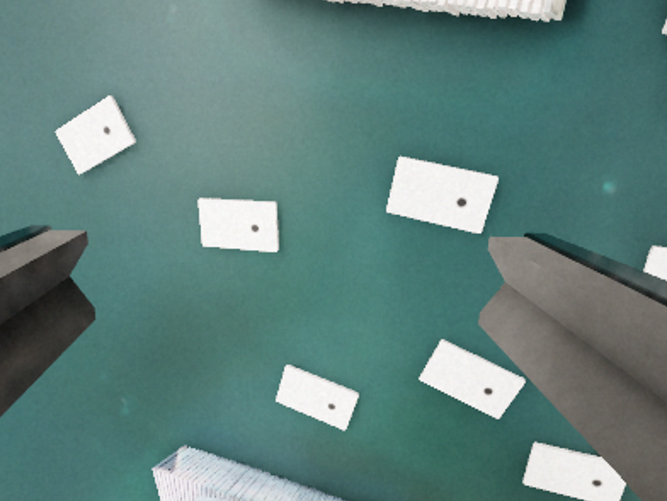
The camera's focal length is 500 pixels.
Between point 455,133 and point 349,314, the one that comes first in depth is point 455,133.
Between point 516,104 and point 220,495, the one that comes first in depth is point 516,104.
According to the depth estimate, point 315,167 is 0.195 metres from the camera.
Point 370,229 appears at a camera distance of 0.198 metres.
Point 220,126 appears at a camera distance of 0.198 metres.
